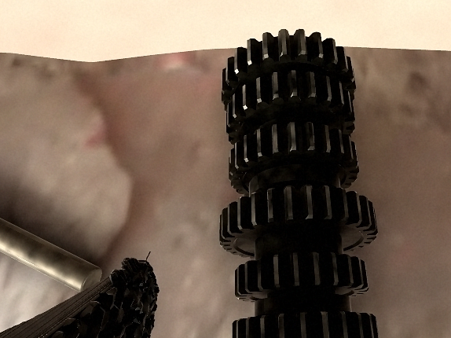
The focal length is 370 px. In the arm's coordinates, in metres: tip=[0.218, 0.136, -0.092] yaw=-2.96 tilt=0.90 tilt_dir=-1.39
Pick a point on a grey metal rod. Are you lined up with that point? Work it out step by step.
Grey metal rod: pixel (44, 253)
Going straight down, the gripper lands at: (308, 280)
Gap right in the image ≈ -0.095 m
Gap up in the image ≈ 0.014 m
Image right, in the arm's axes = (cos(yaw), sin(yaw)) = (cos(-2.96), sin(-2.96)) = (-0.984, -0.181)
Image up, in the arm's axes = (-sin(yaw), cos(yaw)) = (0.181, -0.984)
Move = gap right × image right + gap up × image up = -0.095 × (-0.984, -0.181) + 0.014 × (0.181, -0.984) = (0.096, 0.003) m
Goal = tip + move = (0.218, 0.136) + (0.096, 0.003) = (0.314, 0.139) m
Distance to move = √(0.096² + 0.003²) = 0.096 m
Lined up (within 0.02 m)? 0.096 ≥ 0.02, so no
